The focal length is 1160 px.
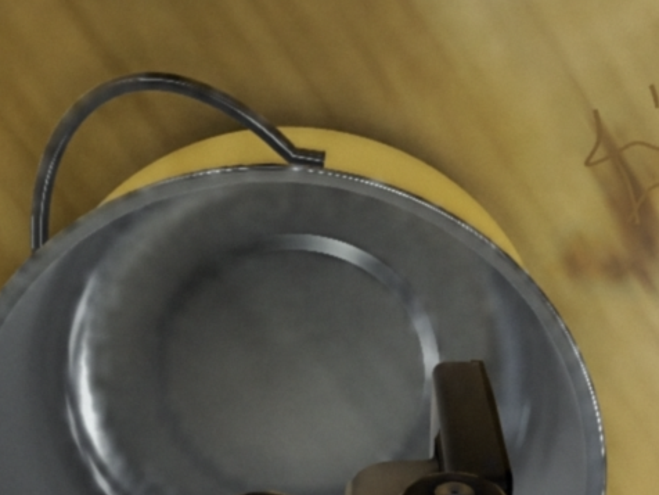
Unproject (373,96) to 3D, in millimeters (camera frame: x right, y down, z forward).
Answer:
(9, -32, 247)

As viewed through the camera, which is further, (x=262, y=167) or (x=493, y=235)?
(x=493, y=235)

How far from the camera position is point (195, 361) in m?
0.26

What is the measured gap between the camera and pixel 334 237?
0.837 feet

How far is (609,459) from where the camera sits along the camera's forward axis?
270 millimetres

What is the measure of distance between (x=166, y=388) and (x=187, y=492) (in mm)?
27

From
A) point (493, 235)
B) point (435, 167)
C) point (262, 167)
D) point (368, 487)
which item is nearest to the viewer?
point (368, 487)

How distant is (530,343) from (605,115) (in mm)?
52

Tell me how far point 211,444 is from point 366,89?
0.293ft

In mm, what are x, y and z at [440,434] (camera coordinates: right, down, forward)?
(14, 24, 147)

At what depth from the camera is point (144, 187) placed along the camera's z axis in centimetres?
19.7

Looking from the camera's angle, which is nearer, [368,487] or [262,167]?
[368,487]

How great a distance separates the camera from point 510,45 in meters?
0.24

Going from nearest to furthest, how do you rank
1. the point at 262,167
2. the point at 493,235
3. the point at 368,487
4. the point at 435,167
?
1. the point at 368,487
2. the point at 262,167
3. the point at 493,235
4. the point at 435,167

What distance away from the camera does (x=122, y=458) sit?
27.1 centimetres

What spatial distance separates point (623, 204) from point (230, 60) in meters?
0.09

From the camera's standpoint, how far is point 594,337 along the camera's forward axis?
0.26 meters

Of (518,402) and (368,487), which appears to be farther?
(518,402)

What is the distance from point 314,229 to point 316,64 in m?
0.04

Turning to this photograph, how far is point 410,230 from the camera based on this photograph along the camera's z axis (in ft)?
0.83

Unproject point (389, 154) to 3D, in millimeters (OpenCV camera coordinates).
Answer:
(12, -19, 235)

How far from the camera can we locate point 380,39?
24.3 cm

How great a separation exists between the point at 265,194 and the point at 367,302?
0.03 metres
